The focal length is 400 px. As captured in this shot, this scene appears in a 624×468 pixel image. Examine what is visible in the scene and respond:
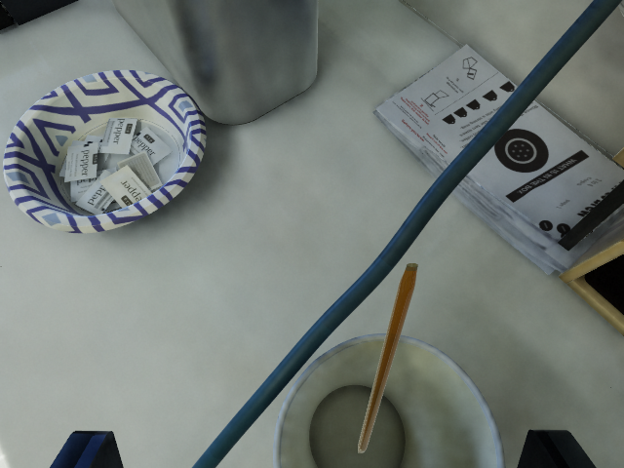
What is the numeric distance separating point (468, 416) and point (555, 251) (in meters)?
0.186

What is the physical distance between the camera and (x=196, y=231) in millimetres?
314

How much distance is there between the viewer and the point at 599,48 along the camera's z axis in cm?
30.4

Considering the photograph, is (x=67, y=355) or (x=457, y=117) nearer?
(x=67, y=355)

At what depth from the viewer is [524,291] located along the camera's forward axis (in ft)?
0.975

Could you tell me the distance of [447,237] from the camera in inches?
12.39

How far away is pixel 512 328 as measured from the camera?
28.6cm

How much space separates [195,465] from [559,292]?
0.895ft

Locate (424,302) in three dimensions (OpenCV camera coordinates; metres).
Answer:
(0.083, 0.051, 0.293)

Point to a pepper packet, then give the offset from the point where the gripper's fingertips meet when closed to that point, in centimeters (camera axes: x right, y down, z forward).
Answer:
(151, 139), offset (-14.2, -12.5, 24.8)

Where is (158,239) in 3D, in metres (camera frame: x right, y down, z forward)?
(-0.121, 0.004, 0.311)

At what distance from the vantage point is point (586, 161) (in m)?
0.338

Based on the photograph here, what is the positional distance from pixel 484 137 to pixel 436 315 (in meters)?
0.166

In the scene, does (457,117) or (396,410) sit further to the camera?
(457,117)

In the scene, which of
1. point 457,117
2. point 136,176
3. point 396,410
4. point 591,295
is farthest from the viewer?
point 457,117

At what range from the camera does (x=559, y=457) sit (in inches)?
2.92

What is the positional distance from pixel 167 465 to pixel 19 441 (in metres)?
0.097

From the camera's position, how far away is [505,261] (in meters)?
0.307
